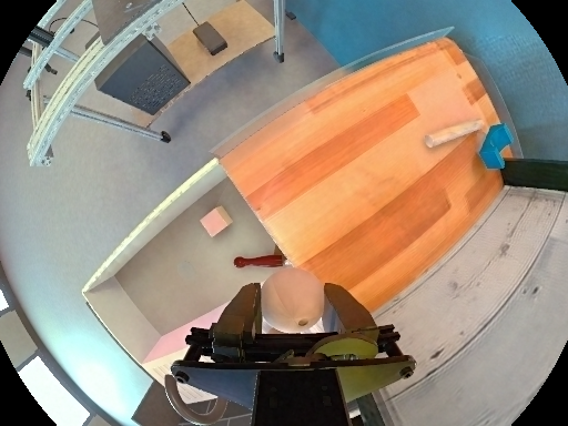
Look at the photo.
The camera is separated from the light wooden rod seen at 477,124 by 18.3 cm.
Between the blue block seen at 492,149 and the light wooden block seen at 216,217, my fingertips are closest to the light wooden block.
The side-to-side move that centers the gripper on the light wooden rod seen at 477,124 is 25.0 cm right.
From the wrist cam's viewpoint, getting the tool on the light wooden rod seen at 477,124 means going up.
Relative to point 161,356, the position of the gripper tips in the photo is higher.
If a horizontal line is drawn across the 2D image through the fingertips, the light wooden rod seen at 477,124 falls above it.
